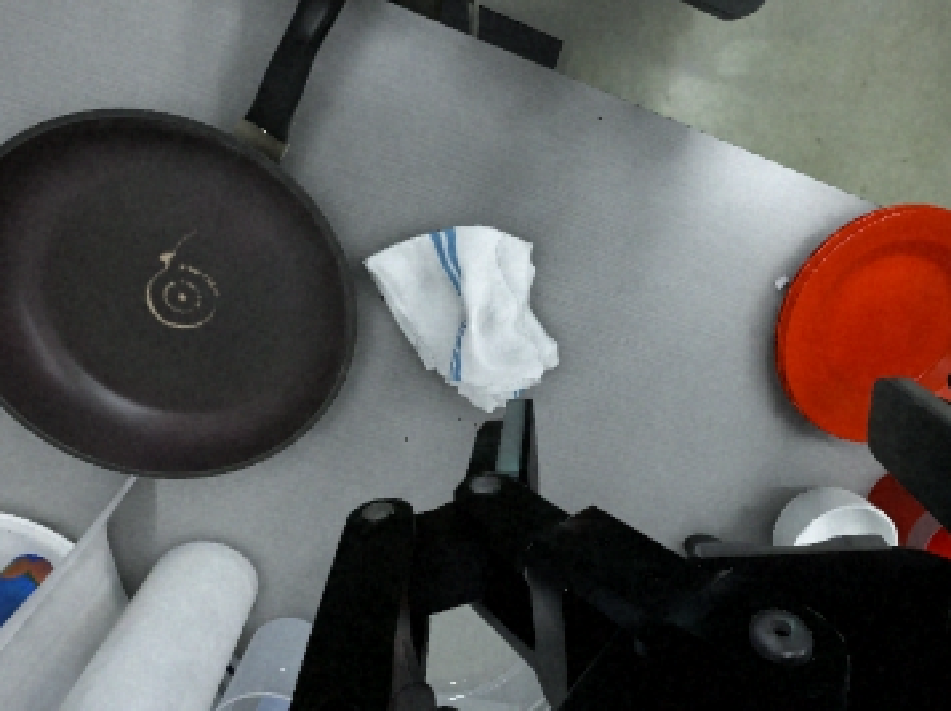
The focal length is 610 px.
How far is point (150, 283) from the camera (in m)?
0.539
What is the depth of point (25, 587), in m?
0.569
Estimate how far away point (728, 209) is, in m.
0.603
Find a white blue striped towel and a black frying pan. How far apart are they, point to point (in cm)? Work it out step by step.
White blue striped towel: pixel (491, 342), depth ≈ 52.3 cm
Black frying pan: pixel (67, 280), depth ≈ 52.8 cm
Offset in the image plane ≈ 37.3 cm
Depth offset = 52.8 − 52.3 = 0.5 cm
Straight-line distance = √(offset in the image plane² + depth offset²) = √(37.3² + 0.5²) = 37.3 cm
